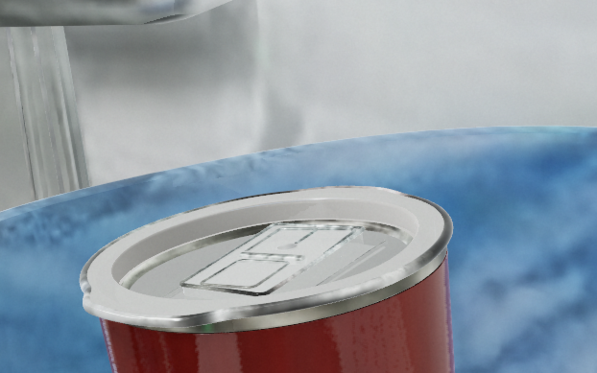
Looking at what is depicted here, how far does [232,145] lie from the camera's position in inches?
61.83

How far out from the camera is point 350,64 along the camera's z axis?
4.925ft

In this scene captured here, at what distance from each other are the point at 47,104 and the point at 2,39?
63 millimetres

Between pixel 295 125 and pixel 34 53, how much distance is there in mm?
198

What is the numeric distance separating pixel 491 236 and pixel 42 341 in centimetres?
25.2

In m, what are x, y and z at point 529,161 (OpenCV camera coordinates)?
(0.125, -0.014, 1.326)

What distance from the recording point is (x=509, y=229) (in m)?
1.337

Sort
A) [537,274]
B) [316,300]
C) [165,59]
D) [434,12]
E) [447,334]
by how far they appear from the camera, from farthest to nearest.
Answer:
1. [165,59]
2. [434,12]
3. [537,274]
4. [447,334]
5. [316,300]

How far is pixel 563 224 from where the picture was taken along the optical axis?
52.07 inches

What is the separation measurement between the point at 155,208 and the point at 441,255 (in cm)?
76.8

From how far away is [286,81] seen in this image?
1.531 meters

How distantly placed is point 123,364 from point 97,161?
42.01 inches

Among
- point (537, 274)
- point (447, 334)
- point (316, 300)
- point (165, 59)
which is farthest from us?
point (165, 59)

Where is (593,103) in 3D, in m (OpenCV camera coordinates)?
(0.171, -0.048, 1.417)

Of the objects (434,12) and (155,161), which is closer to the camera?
(434,12)

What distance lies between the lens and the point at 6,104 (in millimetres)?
1655

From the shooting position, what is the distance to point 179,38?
5.141 ft

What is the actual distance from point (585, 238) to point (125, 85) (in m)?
0.403

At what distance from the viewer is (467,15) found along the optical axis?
1445 millimetres

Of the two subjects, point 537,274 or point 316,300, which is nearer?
point 316,300

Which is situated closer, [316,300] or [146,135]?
[316,300]

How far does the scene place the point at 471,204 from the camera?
4.404 feet

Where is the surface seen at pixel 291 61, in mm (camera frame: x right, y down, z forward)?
(-5, -78, 1525)
